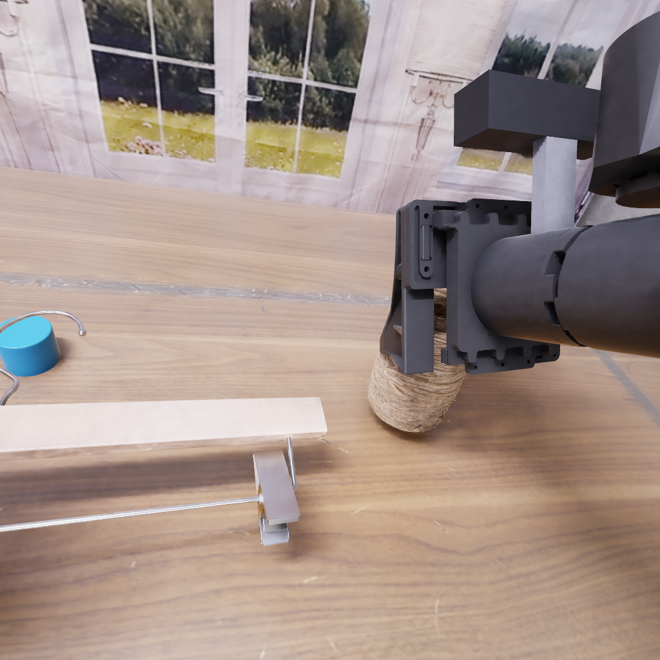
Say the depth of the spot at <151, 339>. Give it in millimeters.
392

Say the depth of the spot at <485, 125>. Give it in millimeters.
187

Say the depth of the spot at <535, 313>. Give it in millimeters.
190

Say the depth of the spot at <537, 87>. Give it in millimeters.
192

